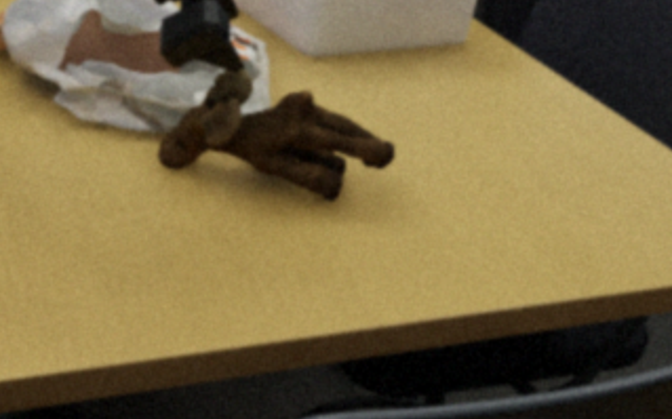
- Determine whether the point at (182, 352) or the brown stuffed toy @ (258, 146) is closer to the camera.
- The point at (182, 352).
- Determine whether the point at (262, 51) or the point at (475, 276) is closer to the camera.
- The point at (475, 276).
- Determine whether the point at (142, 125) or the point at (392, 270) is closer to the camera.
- The point at (392, 270).
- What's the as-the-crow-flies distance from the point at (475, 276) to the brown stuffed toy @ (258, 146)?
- 0.25 meters.
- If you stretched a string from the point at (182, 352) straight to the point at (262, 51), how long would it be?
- 0.64 meters.
